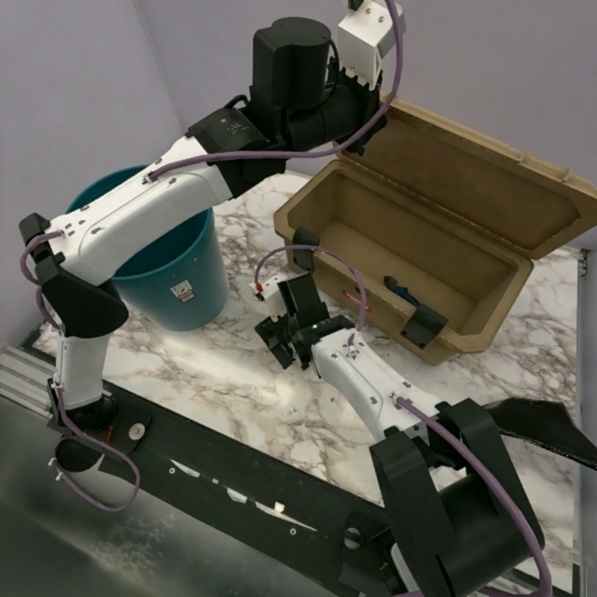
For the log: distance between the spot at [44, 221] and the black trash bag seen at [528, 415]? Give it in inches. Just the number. 30.0
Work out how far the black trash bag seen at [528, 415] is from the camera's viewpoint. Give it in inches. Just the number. 22.6
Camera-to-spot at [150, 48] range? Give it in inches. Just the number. 32.8
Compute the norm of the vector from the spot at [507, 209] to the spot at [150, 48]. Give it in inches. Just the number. 36.4
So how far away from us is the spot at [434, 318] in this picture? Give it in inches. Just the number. 20.6
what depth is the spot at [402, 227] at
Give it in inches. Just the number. 29.0
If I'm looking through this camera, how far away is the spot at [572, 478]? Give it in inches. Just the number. 23.2
